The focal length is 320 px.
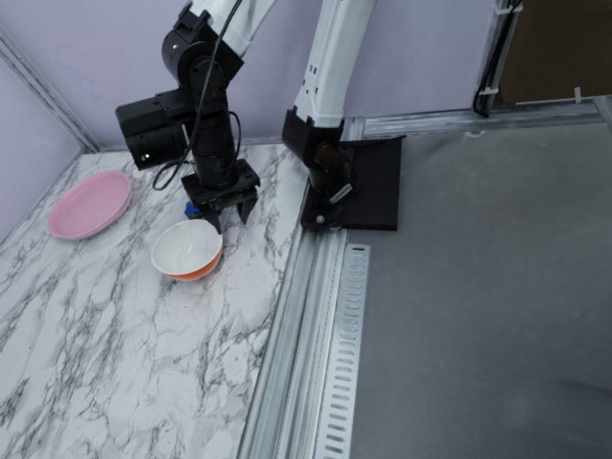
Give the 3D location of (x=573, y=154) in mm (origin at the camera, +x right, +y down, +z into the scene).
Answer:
(424, -119, 550)

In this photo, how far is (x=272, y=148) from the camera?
71.2cm

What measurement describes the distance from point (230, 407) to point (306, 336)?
13.4 centimetres

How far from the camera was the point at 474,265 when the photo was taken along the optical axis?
466 mm

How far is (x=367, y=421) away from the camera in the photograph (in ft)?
1.221

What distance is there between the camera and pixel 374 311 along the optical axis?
45.0 centimetres

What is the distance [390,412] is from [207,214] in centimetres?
34.1

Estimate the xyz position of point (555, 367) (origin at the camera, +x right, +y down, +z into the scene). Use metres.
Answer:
(0.275, 0.155, 0.376)

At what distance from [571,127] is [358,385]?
56.4 cm

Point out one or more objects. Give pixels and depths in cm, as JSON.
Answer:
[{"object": "pink plate", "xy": [77, 223], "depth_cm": 68.2}, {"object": "bowl", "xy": [177, 249], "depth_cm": 54.6}]

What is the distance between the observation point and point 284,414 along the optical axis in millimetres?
398

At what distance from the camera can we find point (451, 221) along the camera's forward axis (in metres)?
0.515

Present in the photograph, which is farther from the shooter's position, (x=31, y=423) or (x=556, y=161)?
(x=556, y=161)

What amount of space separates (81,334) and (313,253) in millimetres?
415

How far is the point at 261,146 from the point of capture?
726mm

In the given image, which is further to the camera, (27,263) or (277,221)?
(27,263)

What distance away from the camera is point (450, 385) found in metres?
0.381
